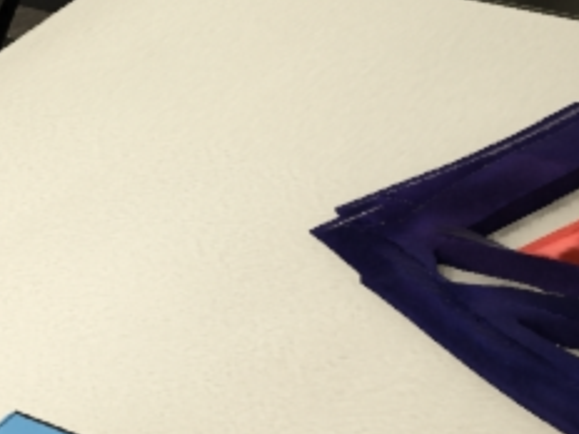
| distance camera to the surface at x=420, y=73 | 1.045 metres. |
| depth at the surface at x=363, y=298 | 0.856 metres. |
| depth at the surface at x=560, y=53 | 1.058 metres. |
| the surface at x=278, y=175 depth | 0.955 metres. |
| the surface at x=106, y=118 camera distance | 1.018 metres. |
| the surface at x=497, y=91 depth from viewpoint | 1.023 metres. |
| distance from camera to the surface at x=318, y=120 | 1.004 metres. |
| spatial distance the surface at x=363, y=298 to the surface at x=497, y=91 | 0.219 metres. |
